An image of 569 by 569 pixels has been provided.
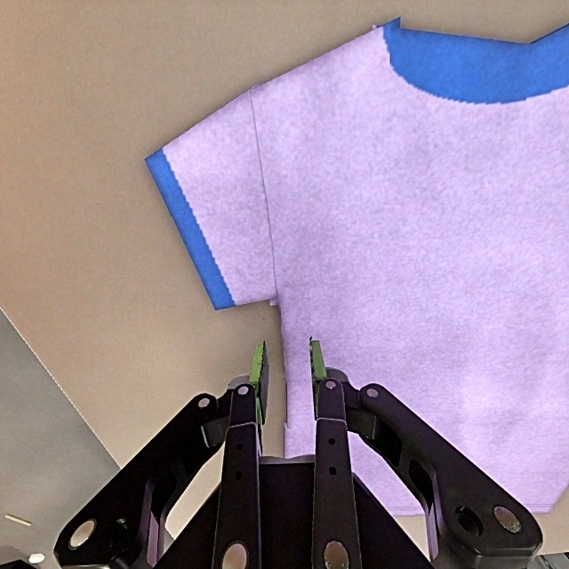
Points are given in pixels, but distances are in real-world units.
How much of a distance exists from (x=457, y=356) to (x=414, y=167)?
0.151 m

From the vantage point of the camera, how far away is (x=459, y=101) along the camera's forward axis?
0.118 metres

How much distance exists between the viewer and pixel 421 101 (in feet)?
0.386

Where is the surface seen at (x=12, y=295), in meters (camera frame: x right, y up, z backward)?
(-0.207, -0.008, -0.163)

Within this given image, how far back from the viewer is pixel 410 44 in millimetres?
110

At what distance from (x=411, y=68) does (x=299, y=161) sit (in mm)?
72

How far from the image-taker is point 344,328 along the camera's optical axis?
165 mm

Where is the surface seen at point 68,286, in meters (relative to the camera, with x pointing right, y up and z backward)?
(-0.162, -0.002, -0.161)

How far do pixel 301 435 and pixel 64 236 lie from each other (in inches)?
9.91

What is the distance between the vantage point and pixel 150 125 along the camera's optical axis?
0.414 feet

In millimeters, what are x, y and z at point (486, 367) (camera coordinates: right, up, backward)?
(168, -69, -178)

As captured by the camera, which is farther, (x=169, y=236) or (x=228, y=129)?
(x=169, y=236)

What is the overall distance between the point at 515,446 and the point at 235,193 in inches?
13.53

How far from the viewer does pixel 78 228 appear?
0.146 m

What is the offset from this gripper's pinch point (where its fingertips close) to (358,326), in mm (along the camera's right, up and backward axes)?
(54, 17, -12)

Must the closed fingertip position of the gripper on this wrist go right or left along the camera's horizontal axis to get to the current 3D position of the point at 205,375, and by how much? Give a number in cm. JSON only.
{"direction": "left", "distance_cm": 7.2}

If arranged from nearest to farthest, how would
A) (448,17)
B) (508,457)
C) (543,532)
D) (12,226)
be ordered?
1. (448,17)
2. (12,226)
3. (508,457)
4. (543,532)

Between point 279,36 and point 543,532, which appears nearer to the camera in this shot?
point 279,36

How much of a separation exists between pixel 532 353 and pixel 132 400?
0.345 meters

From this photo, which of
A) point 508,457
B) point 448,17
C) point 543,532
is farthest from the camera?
point 543,532

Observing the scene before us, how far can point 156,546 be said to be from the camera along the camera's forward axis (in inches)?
2.80

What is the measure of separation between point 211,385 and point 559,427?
326 millimetres

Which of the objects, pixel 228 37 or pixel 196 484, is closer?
pixel 228 37

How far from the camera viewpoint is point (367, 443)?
0.102 m

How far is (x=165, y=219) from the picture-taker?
0.472ft

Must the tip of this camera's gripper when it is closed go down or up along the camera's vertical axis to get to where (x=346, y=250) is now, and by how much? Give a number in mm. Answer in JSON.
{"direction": "up", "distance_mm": 72}

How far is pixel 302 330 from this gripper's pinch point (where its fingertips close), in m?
0.021
